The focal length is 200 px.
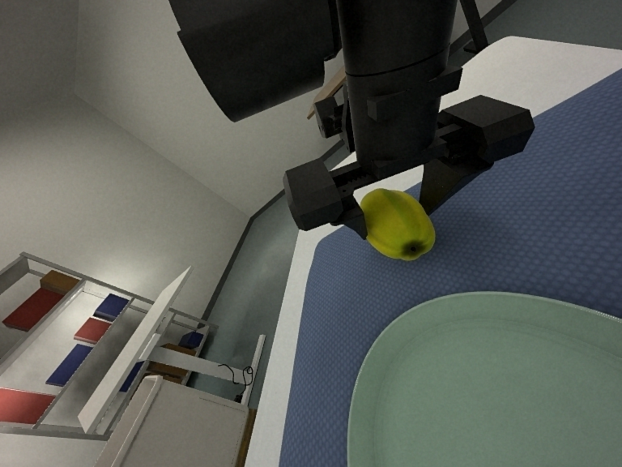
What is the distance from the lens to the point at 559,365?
0.392 feet

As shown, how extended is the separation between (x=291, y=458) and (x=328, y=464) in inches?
1.92

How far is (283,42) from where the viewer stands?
86 mm

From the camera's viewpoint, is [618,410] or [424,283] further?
[424,283]

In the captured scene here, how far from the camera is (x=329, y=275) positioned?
323 millimetres

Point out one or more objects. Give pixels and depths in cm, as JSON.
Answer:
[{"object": "yellow starfruit", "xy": [389, 229], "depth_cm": 18.7}]

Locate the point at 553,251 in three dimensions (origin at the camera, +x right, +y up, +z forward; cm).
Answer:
(18.2, -1.4, 15.3)

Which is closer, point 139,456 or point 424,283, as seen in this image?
point 424,283

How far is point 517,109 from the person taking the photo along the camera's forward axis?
145 mm

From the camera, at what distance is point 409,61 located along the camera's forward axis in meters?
0.10

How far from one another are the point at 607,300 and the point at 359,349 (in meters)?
0.18

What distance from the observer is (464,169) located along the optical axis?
0.542 feet

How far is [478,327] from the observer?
154mm

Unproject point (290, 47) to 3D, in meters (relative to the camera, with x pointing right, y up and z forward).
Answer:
(-0.009, 0.080, 0.088)

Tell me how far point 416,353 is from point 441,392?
2.8 cm

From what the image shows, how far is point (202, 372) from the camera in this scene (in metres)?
1.31

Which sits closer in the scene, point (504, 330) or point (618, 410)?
point (618, 410)

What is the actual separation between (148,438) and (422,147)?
1.24 m
